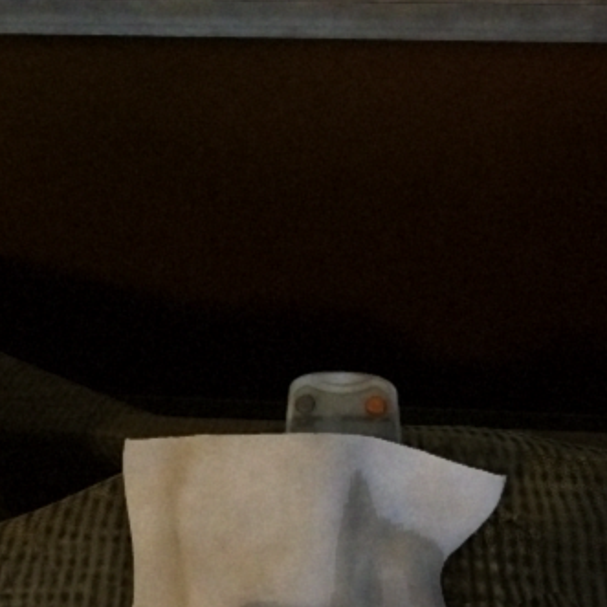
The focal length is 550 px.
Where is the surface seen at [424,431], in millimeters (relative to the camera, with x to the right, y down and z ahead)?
(56, 57, 254)

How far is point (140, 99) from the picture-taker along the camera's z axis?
44.7 cm

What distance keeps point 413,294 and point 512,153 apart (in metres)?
0.261

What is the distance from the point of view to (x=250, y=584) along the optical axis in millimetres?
183

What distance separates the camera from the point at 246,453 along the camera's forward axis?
0.192 meters

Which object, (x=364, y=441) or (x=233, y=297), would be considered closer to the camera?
(x=364, y=441)

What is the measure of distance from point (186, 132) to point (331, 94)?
0.136 meters

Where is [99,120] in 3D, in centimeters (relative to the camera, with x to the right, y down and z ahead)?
(-17.3, -16.1, 47.2)

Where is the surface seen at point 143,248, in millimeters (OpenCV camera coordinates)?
(-181, -68, 646)

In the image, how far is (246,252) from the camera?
63.3 centimetres

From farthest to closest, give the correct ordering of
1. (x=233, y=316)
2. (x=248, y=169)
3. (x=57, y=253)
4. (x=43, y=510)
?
1. (x=233, y=316)
2. (x=57, y=253)
3. (x=248, y=169)
4. (x=43, y=510)

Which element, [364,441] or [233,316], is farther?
[233,316]

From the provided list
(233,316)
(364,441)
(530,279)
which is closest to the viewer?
(364,441)

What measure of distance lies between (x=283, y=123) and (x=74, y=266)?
37.3cm

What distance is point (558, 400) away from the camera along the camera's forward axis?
3.171 feet

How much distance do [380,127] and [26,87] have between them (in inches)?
11.44

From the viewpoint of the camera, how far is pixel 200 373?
3.216 feet

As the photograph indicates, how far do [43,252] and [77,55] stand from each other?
0.317 m

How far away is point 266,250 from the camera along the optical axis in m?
0.626

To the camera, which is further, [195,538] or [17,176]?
[17,176]

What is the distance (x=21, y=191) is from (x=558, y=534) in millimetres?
562

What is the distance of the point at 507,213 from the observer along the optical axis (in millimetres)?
528

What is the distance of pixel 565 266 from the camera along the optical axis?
1.969ft
